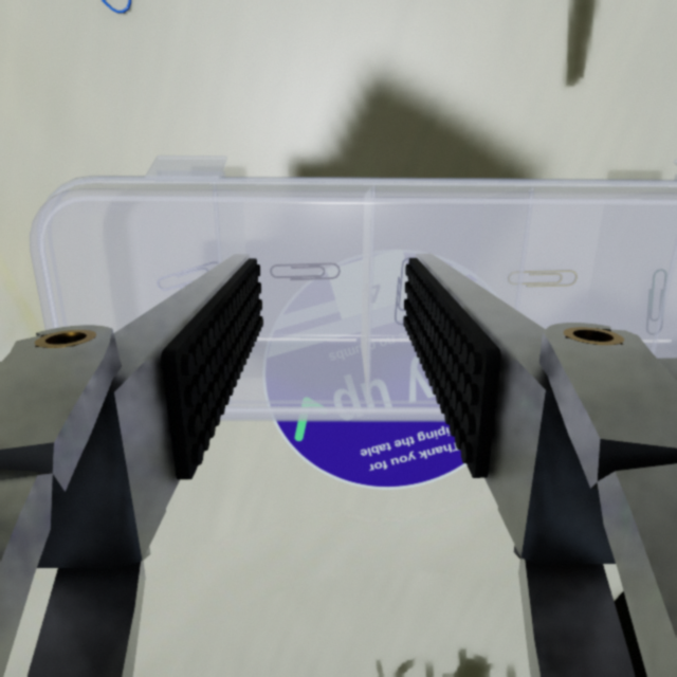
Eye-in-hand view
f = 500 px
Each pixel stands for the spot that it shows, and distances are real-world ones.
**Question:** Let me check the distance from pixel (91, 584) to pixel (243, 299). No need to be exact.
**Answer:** about 7 centimeters

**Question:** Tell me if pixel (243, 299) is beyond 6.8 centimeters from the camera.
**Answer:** yes

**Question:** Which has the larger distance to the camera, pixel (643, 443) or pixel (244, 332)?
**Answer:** pixel (244, 332)

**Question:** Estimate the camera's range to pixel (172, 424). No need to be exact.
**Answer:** about 7 centimeters

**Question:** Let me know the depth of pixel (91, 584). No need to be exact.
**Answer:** about 6 centimeters

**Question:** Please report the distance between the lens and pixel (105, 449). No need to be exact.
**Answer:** about 5 centimeters

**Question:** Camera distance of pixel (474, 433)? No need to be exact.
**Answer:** about 7 centimeters

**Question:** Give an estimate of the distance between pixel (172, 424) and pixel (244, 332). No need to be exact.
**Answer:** about 4 centimeters

